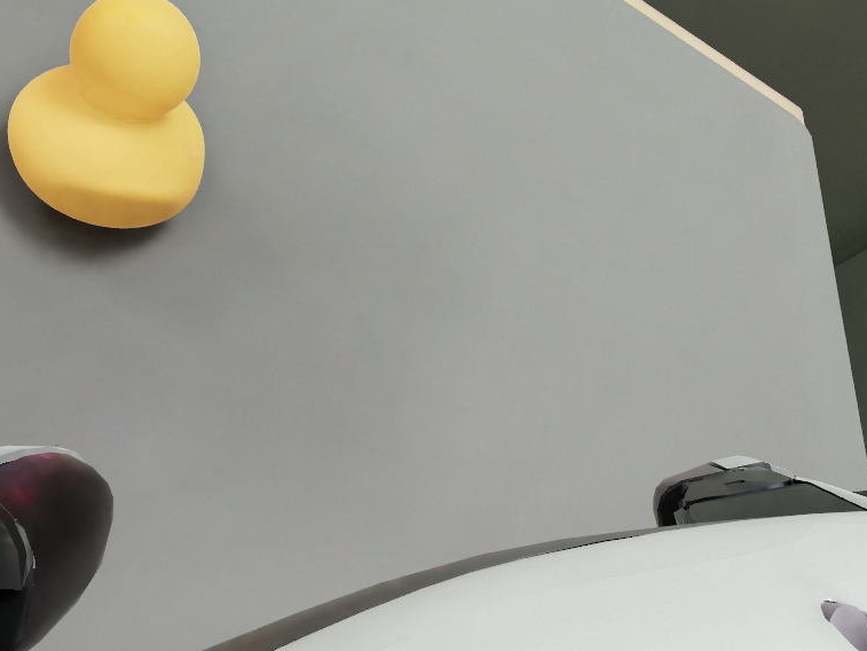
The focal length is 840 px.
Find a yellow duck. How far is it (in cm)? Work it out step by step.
Position in the image: (80, 134)
Edge pixels: (9, 114), (188, 106)
Size in the image = √((188 − 9)² + (114 − 106)²) = 179 px
True size ≈ 5.9 cm
Distance = focal length × true size / size in the image = 840 × 5.9 / 179 = 27.7 cm
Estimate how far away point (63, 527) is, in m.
0.130
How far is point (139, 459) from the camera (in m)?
0.254
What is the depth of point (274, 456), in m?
0.276
